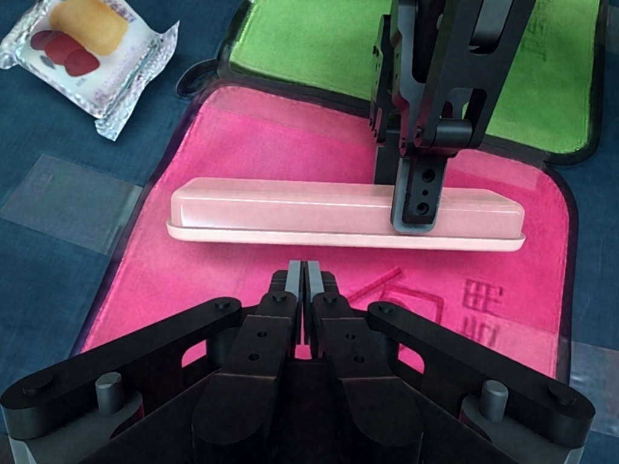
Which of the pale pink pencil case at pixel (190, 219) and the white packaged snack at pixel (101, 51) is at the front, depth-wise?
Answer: pale pink pencil case
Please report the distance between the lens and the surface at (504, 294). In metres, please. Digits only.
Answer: 0.220
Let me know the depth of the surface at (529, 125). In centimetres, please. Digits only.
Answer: 25.5
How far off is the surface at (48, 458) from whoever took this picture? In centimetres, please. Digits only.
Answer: 6.1
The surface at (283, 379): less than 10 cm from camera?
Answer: yes
